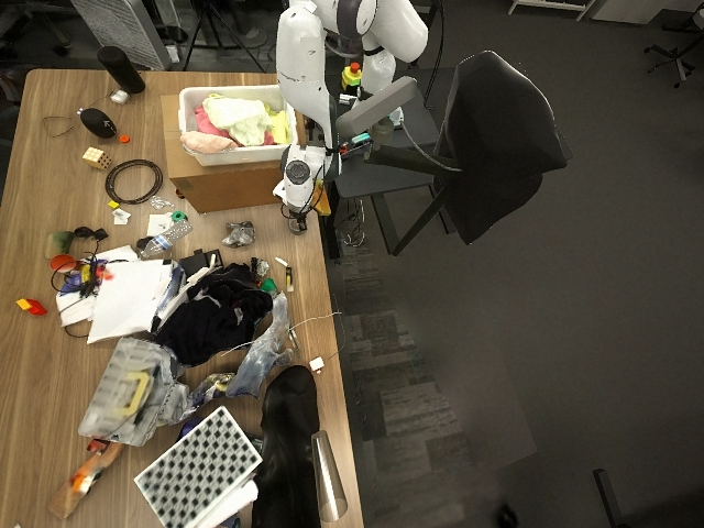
[request] For this photo, is the black portable speaker at column 96, row 119 or the clear cup at column 329, row 509 closer to the camera?
[reply] The clear cup
[request] camera to the black cloth at column 222, row 327 distance pls
[reply] Roughly 0.913 m
[request] Compare the depth of the point at column 491, row 211 and the point at column 260, row 458. Which is farther?
[reply] The point at column 260, row 458
[request] Depth to the point at column 319, row 295, please.
[reply] Roughly 1.126 m
[request] Tell me how far into the scene the sorting case at column 113, row 400 sits, measured from the camera.
[reply] Roughly 0.845 m
